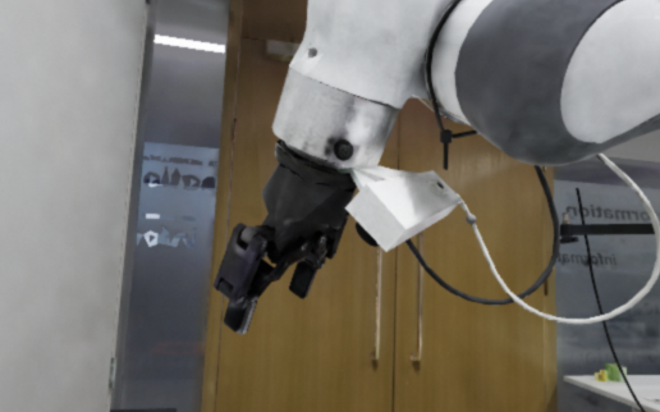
From this vantage point, how far off is point 612,78? Answer in a sentence. Answer: Measured from the camera, point 612,78 is 179 millimeters away.
Which is the more distant of point 55,239 and point 447,0? Answer in a sentence. Answer: Comparing point 447,0 and point 55,239, the more distant object is point 55,239.
What is the distance between the camera and point 421,221? Answer in a sentence. Answer: The camera depth at point 421,221 is 240 millimeters.
